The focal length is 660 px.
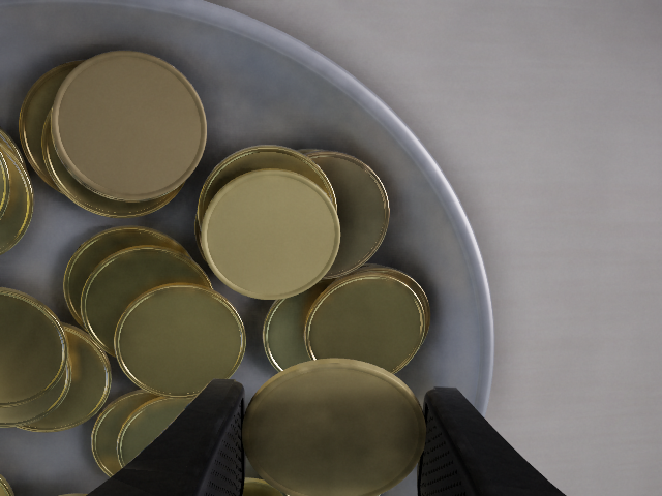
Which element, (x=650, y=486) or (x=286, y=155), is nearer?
(x=286, y=155)

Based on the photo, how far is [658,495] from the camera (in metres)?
0.237

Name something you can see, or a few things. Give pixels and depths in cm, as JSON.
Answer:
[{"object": "gold coin", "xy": [327, 420], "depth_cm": 11.9}, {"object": "dull brownish-gold coin", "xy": [133, 135], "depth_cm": 15.0}]

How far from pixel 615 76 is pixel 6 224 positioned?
0.524 feet

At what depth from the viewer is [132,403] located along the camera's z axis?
0.594 ft

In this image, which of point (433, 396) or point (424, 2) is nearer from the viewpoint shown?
point (433, 396)

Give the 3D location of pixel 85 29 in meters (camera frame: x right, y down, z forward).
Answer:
(-0.052, -0.047, 0.141)

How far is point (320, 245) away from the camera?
16.3 centimetres

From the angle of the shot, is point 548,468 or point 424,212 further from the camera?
point 548,468

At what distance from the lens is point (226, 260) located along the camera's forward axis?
0.161 m

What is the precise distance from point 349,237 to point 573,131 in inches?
2.73

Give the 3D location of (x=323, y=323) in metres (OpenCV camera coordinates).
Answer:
(-0.002, 0.020, 0.176)

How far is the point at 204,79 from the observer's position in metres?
0.155

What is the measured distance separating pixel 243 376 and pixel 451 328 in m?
0.060

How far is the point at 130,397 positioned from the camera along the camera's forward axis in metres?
0.180

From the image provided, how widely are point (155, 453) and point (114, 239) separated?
0.083m

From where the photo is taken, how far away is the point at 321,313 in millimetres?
174

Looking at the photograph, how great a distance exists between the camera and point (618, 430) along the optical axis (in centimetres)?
22.2
